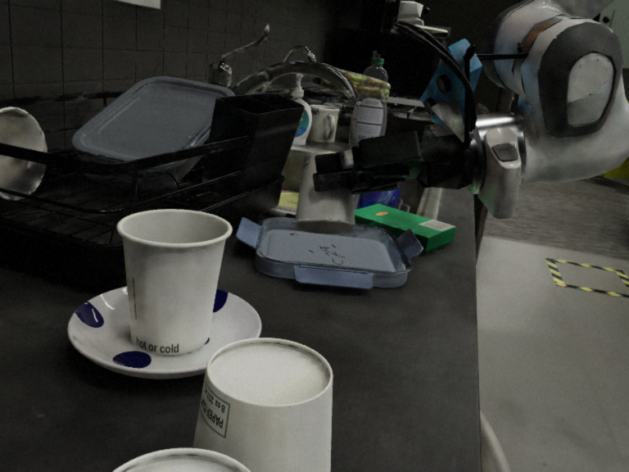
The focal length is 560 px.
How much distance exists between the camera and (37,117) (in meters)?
0.781

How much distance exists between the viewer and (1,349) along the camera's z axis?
40.5cm

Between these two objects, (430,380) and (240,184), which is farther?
(240,184)

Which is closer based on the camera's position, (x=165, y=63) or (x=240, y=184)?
(x=240, y=184)

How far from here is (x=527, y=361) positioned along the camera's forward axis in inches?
88.87

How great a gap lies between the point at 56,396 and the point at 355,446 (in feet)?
0.636

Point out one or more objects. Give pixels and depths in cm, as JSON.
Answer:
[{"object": "white cup", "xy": [170, 251], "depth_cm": 37.0}, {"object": "food container", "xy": [349, 251], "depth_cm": 67.5}, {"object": "clear soap bottle", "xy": [371, 124], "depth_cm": 134.7}]

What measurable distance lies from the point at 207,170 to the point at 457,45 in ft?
1.035

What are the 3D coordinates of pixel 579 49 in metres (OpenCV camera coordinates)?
(0.253, -0.178, 0.536)

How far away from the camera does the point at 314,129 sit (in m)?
1.422

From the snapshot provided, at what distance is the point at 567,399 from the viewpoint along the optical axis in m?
2.026

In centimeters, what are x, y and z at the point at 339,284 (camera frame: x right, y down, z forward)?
(2.5, 4.8, 55.7)

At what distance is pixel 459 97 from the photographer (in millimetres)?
594

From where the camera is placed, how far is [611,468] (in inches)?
66.57

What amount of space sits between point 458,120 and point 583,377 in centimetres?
194.6

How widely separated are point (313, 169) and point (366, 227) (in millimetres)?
111

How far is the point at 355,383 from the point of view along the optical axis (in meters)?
0.415

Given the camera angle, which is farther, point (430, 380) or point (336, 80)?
point (336, 80)
